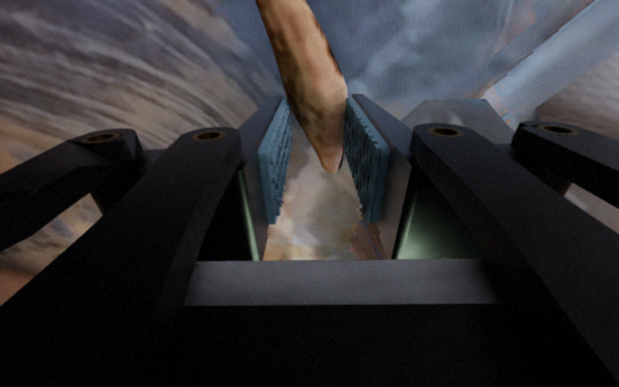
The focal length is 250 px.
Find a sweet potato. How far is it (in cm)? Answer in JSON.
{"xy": [314, 55], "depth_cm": 8.8}
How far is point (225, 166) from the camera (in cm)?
3.7
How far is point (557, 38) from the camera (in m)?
0.12
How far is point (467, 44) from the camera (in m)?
0.12
